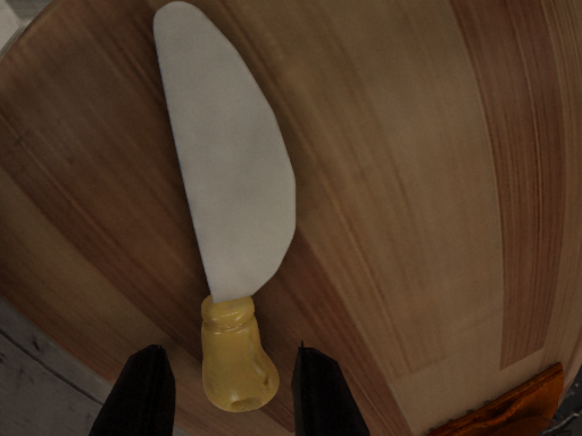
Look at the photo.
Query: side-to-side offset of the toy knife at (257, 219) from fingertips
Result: 0.7 centimeters right, more or less.
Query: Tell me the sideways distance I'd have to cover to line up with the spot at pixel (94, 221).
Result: Probably 3.8 centimeters left.
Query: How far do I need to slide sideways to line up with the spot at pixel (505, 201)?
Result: Estimate: 8.4 centimeters right.
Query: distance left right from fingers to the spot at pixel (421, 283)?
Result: My estimate is 6.2 centimeters right.
